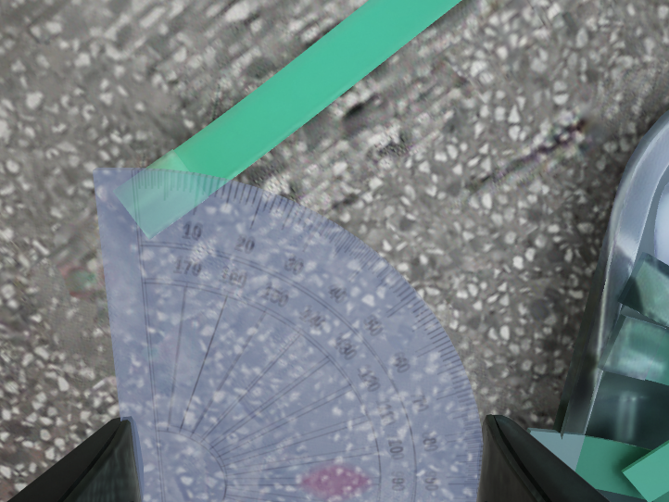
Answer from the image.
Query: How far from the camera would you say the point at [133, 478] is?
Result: 9.2 centimetres or so.
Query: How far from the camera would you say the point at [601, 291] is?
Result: 17.3 centimetres or so.
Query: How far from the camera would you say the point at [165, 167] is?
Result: 16.2 centimetres or so.
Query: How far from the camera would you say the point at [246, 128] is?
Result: 16.5 centimetres or so.
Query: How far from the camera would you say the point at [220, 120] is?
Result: 16.3 centimetres or so.
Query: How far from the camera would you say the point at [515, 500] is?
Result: 7.9 centimetres or so.
